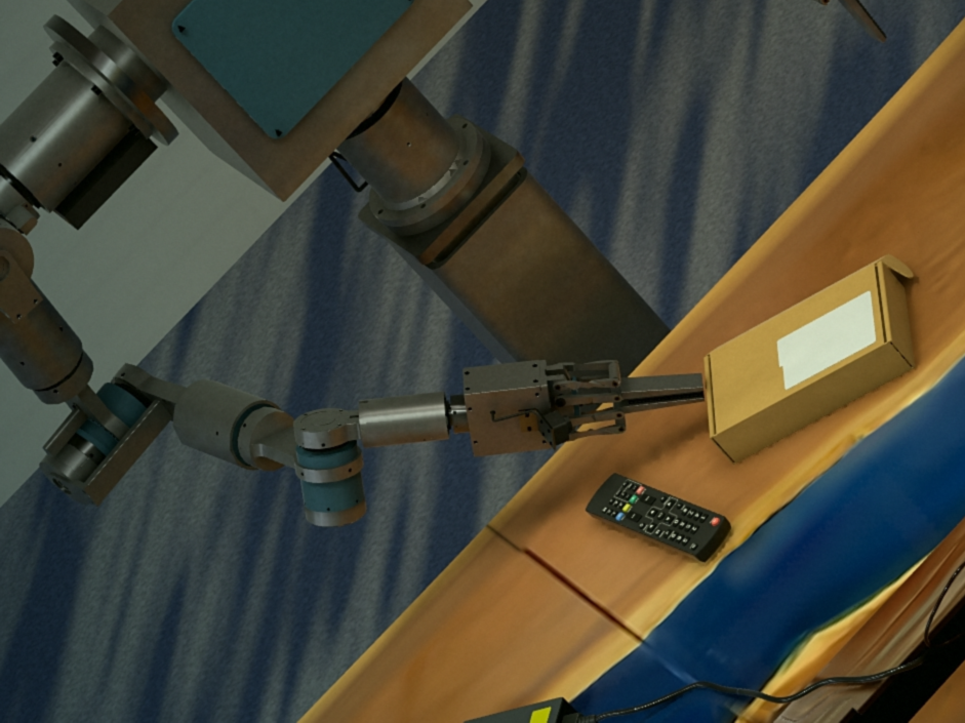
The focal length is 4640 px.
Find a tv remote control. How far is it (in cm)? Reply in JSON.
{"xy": [648, 513], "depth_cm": 445.8}
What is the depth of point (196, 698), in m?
6.036
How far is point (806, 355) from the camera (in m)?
4.436
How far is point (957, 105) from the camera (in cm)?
463.8
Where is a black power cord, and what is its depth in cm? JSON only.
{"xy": [671, 695], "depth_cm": 428.0}
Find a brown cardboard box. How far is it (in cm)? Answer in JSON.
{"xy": [741, 383], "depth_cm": 446.8}
